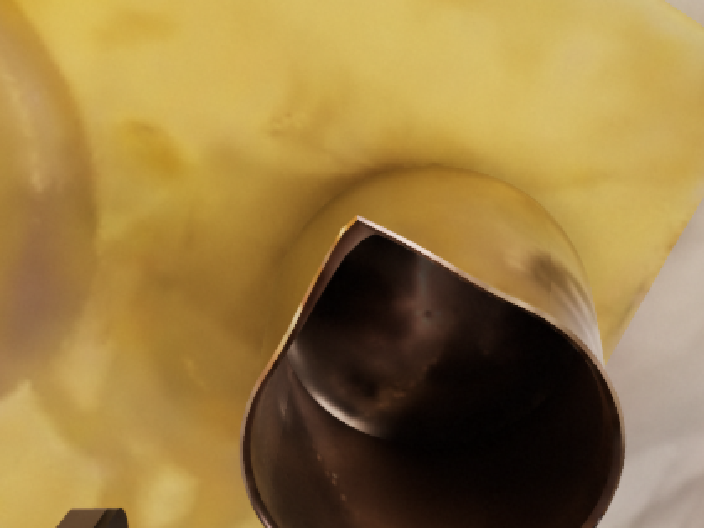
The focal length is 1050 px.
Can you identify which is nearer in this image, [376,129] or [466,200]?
[466,200]

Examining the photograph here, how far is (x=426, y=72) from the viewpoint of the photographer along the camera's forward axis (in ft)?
0.780

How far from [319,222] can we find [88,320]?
70 millimetres

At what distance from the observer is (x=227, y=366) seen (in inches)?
10.51

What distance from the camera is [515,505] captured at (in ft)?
0.747

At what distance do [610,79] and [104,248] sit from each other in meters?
0.125

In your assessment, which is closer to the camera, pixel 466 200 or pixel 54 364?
pixel 466 200

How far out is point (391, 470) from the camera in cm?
25.2

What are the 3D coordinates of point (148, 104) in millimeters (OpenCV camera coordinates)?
(-47, -36, 243)

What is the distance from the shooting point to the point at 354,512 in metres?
0.229

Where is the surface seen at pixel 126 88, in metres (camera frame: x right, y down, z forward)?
(-0.052, -0.040, 0.242)

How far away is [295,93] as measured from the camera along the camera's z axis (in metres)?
0.240

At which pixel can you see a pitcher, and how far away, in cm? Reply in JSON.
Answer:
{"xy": [393, 324], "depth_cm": 25.6}

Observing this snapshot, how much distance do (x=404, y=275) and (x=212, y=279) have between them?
0.048 meters

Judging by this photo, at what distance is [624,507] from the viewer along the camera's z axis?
0.923 feet

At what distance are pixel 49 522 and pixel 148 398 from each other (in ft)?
0.168

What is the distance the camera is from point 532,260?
206 mm
